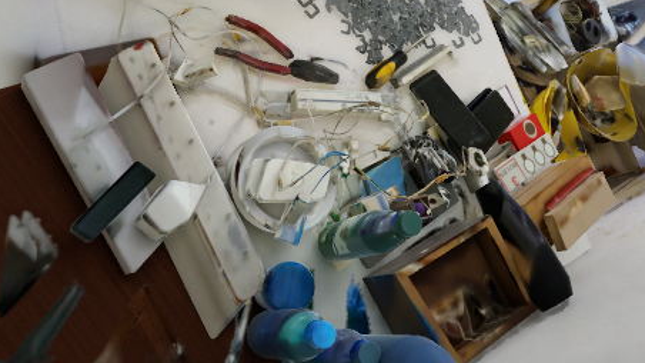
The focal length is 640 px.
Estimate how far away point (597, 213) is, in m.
1.136
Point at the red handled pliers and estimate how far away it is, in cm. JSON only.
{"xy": [300, 72], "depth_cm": 100.4}
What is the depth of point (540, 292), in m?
1.026
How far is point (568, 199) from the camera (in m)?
1.109
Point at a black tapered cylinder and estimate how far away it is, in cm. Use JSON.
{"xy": [548, 277], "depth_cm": 102.4}
